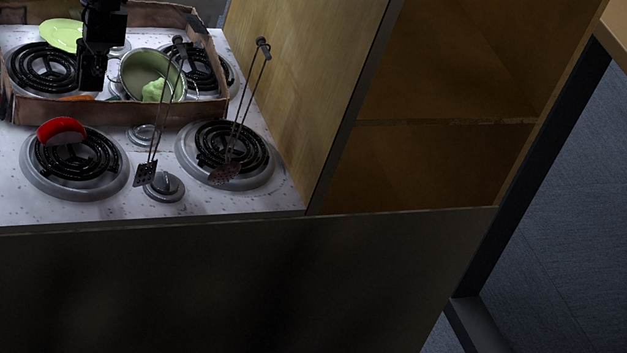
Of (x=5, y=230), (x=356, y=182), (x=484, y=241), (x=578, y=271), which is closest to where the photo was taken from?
(x=5, y=230)

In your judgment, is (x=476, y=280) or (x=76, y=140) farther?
(x=476, y=280)

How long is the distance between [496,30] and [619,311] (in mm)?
998

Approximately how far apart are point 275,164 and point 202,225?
0.150m

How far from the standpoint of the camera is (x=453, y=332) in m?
2.152

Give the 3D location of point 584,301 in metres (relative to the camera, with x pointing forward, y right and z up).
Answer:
(2.324, 0.547, -0.252)

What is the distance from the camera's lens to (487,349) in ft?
6.872

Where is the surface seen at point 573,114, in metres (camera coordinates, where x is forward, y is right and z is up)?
(1.895, 0.428, 0.101)

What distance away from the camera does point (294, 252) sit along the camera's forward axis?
147.5cm

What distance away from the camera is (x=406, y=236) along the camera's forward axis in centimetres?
153.4

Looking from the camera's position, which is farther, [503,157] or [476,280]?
[476,280]

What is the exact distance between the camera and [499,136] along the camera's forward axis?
5.041ft

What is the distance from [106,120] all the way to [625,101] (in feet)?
6.058

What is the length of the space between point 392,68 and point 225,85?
0.722 ft

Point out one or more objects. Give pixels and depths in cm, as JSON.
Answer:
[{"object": "skimmer ladle", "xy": [229, 168], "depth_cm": 134.1}, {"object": "dark grey slotted spatula", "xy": [138, 182], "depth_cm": 132.0}]

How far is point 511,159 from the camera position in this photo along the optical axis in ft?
4.970

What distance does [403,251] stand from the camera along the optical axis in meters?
1.556

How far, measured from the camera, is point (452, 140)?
1.639 meters
